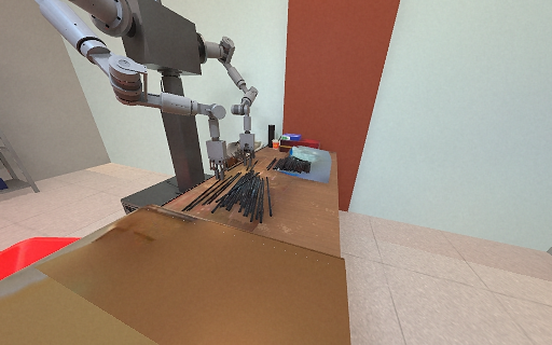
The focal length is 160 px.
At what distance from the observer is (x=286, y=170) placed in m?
1.04

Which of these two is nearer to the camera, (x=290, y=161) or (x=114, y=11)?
(x=114, y=11)

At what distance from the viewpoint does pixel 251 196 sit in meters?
0.73

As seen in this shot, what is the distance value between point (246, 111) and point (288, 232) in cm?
74.2

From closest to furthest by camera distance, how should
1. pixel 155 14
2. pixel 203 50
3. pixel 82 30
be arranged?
pixel 82 30, pixel 155 14, pixel 203 50

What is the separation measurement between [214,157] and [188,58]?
61.5 cm

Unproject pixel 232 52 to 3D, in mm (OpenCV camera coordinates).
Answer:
(-317, -873, 1164)

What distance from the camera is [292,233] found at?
0.54 metres

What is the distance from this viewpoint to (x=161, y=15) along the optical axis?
29.94 inches

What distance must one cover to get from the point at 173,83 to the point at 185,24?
325 millimetres

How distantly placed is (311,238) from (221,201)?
15.77 inches

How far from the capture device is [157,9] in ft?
2.44

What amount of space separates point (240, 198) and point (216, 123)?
383mm

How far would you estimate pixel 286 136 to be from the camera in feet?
4.74

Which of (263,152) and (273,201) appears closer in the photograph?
(273,201)

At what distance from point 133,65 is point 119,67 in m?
0.04

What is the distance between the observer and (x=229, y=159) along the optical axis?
1.53 metres

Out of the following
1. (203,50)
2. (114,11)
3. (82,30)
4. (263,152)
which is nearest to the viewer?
(82,30)

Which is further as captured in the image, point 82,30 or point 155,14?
point 155,14

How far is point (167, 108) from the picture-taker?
0.60m

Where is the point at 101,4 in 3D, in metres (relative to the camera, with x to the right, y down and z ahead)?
(-0.628, -0.605, 0.578)

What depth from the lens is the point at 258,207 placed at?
2.160 ft

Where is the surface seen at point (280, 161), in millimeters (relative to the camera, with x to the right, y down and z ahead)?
(37, -85, 1209)
